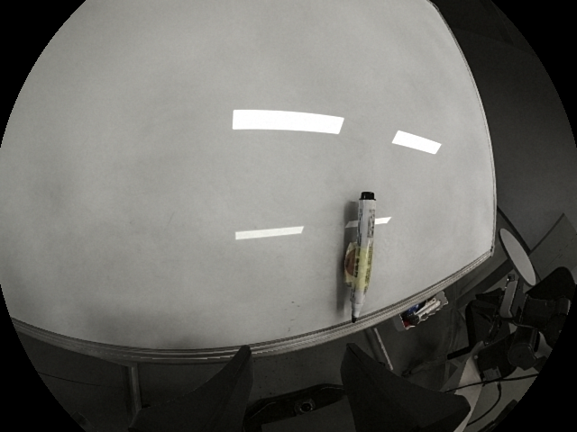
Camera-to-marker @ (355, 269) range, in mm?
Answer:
177 mm
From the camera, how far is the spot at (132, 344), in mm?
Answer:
132 mm
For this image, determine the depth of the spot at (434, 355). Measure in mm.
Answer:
855 mm
